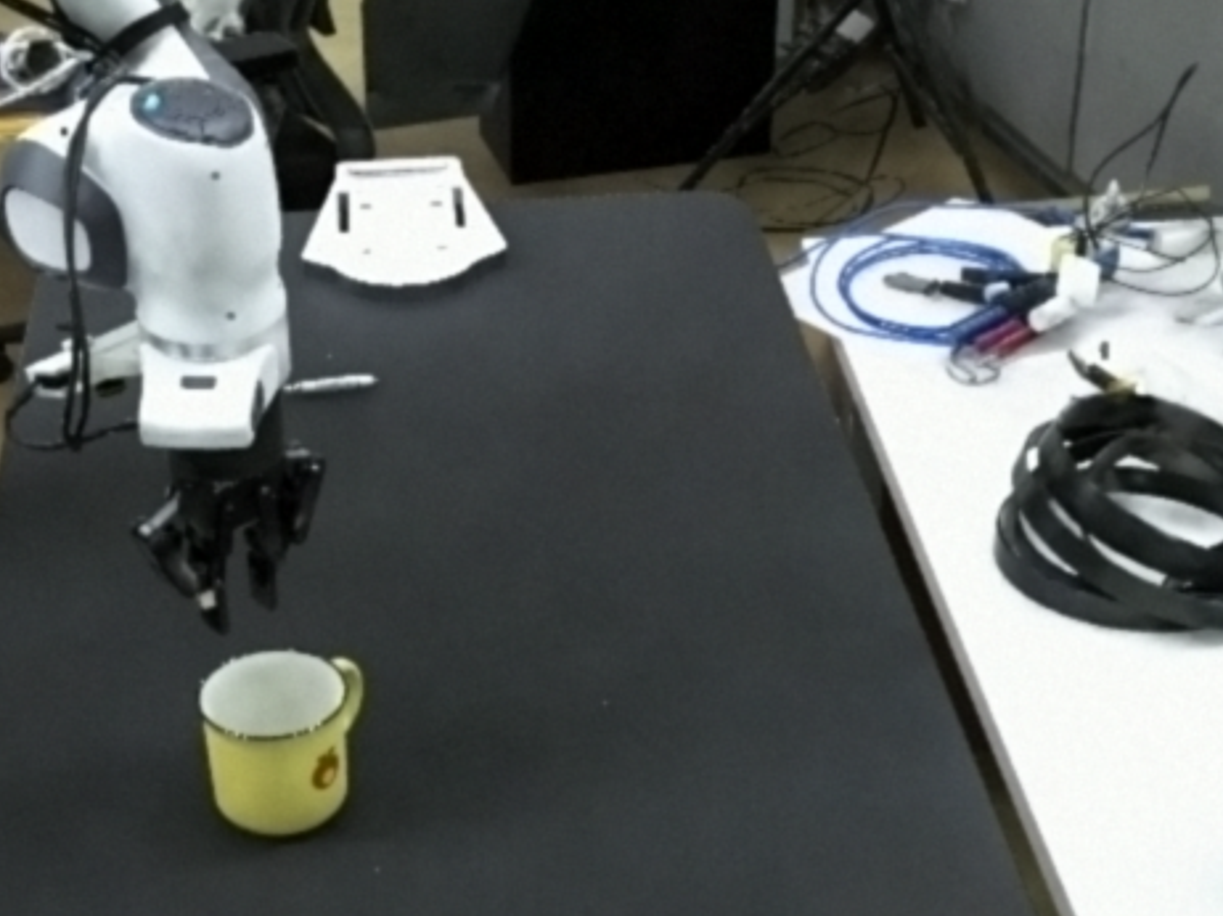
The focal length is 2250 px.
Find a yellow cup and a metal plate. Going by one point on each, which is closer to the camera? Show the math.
Yellow cup: pixel (266, 694), depth ~ 147.6 cm
Metal plate: pixel (411, 197), depth ~ 221.1 cm
Compare the depths: 147.6 < 221.1
Closer to the camera: yellow cup
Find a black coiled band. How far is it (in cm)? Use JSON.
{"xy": [1205, 615], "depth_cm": 160.7}
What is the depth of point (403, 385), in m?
1.933
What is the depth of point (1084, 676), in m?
1.591
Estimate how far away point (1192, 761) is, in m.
1.508
